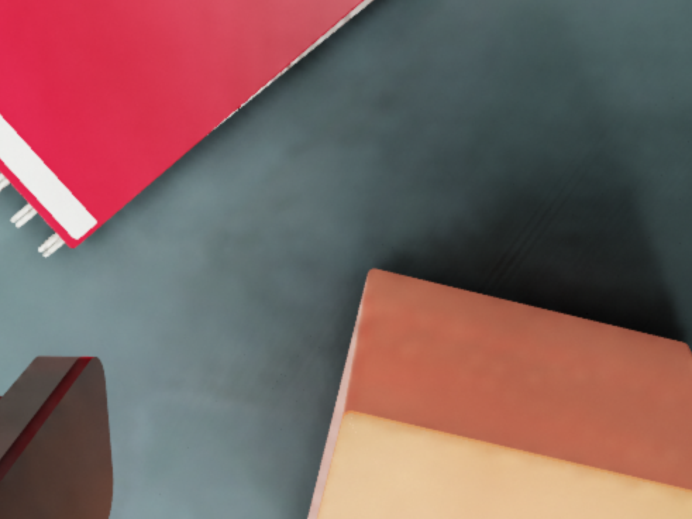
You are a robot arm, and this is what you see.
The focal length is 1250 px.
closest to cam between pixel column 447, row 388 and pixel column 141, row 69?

Pixel column 447, row 388

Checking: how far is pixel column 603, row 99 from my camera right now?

9.4 inches

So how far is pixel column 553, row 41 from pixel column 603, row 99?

0.6 inches

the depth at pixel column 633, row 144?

9.5 inches

